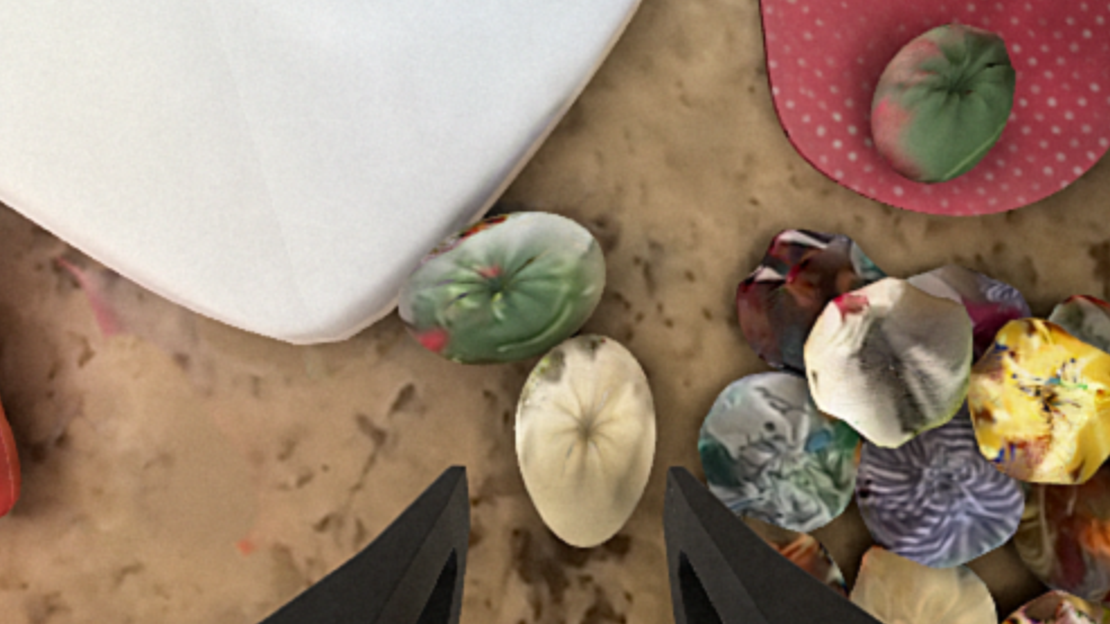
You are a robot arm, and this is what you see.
- What's the physical length of the fabric yo-yo at (564, 395), in mm? Leave out the unit.
= 45
- check: width of the green fabric yo-yo at (964, 86) < 43 mm? Answer yes or no.
= yes
- Width of the fabric yo-yo at (564, 395) please. Answer in mm. Leave out the unit.
= 30
- What's the distance to the fabric yo-yo at (564, 395) from the camera position, in mm? Leave out the unit.
= 127
